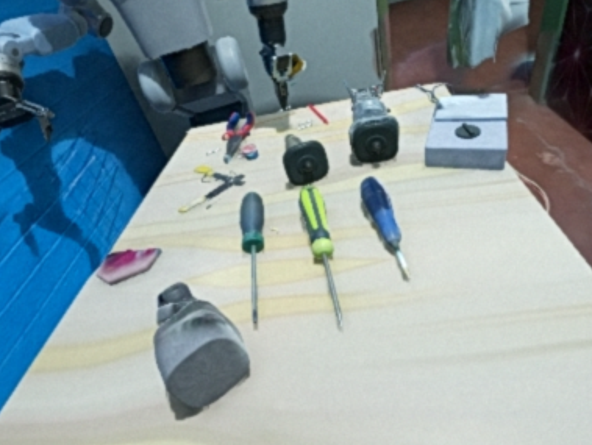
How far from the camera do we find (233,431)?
0.32 meters

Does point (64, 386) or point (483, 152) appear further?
point (483, 152)

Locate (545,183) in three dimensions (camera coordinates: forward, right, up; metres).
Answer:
(1.089, 0.822, 0.143)

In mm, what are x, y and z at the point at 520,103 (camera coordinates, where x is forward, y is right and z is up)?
(1450, 1010, 551)

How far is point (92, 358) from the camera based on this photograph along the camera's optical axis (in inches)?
16.05

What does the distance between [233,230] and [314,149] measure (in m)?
0.18

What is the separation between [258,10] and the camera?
53.6 centimetres

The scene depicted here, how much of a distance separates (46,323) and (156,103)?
0.69 meters

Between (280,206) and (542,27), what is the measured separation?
1492mm

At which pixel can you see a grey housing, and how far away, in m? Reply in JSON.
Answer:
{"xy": [205, 353], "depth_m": 0.305}

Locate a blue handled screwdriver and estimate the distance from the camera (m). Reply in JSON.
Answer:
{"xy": [375, 191], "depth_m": 0.441}

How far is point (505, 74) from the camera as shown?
5.506 feet

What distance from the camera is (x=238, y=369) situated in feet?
1.09

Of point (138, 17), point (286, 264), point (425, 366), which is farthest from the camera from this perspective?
point (138, 17)

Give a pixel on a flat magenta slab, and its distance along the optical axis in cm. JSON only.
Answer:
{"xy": [113, 275], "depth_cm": 48.4}

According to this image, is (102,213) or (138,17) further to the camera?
(102,213)

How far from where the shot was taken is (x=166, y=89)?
87.6cm

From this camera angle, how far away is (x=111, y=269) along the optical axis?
0.49 metres

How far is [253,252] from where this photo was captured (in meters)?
0.44

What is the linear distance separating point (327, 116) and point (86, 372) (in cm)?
59.0

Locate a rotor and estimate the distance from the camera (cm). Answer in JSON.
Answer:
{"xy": [303, 170], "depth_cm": 52.9}
